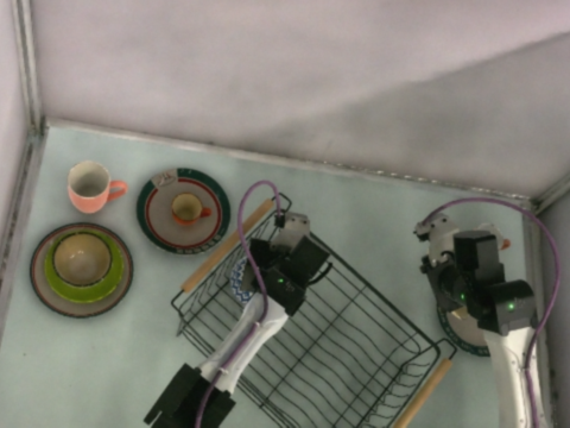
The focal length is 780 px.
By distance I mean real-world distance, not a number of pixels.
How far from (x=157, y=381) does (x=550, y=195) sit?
101.8cm

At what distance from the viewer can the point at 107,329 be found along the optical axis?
153.1 cm

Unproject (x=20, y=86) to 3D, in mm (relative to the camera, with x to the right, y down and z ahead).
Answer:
(-518, -250, 1526)

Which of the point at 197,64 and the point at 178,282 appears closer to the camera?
the point at 197,64

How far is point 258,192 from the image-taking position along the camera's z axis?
1.73 m

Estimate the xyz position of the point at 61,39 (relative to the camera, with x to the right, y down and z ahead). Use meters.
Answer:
(-0.413, -0.321, 1.437)

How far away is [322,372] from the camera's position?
159.8 cm

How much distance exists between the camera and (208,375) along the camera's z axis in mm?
1089

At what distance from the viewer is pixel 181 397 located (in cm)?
107.8

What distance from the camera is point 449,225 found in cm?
128.1

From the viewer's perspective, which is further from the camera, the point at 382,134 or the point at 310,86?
the point at 382,134

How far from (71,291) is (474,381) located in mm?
855

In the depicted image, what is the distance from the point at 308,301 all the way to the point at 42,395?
0.56 m

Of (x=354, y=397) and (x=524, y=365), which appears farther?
(x=354, y=397)

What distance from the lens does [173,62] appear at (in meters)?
1.48

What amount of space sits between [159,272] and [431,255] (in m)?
0.59

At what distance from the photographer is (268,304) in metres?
1.19
